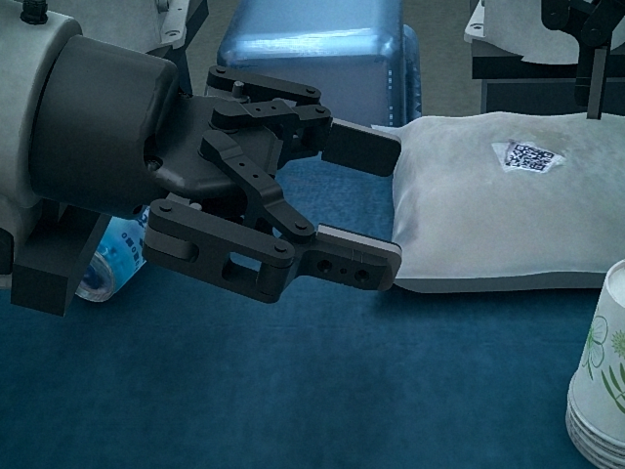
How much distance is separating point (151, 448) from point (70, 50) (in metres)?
0.243

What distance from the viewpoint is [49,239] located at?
389mm

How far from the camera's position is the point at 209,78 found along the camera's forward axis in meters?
0.423

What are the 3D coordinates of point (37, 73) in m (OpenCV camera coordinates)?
(-0.111, -0.065, 0.335)

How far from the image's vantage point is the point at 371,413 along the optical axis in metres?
0.494

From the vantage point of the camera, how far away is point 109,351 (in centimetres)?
55.7

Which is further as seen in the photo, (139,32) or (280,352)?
(139,32)

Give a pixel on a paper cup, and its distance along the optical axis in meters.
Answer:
(610, 446), 0.437 meters

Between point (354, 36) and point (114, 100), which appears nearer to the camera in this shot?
point (114, 100)

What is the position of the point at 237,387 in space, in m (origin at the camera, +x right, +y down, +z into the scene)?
(-0.047, 0.096, 0.520)

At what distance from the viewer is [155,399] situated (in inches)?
20.39

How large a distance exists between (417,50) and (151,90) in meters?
0.774

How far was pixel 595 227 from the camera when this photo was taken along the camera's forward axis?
55.8 cm

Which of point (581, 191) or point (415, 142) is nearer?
point (581, 191)

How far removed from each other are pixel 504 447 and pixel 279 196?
21.6cm

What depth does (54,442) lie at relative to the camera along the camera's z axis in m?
0.496

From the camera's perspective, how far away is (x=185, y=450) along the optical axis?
1.582 feet

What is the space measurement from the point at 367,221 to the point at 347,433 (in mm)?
216
